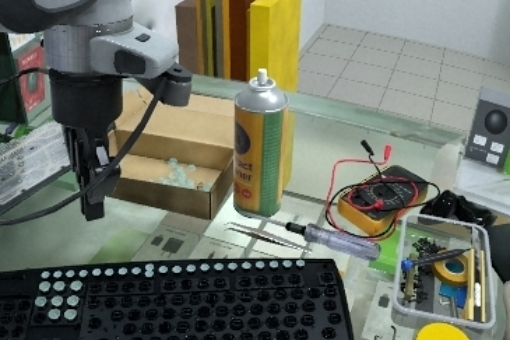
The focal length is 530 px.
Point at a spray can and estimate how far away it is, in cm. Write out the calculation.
Pixel: (261, 151)
Edge pixels: (233, 143), (285, 143)
Size in pixels = 285 - 233 = 52 px
True size ≈ 6.2 cm
Distance = focal length × true size / size in pixels = 530 × 6.2 / 52 = 63.2 cm
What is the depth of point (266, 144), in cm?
61.1
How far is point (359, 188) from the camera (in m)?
0.666
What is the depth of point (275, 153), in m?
0.625
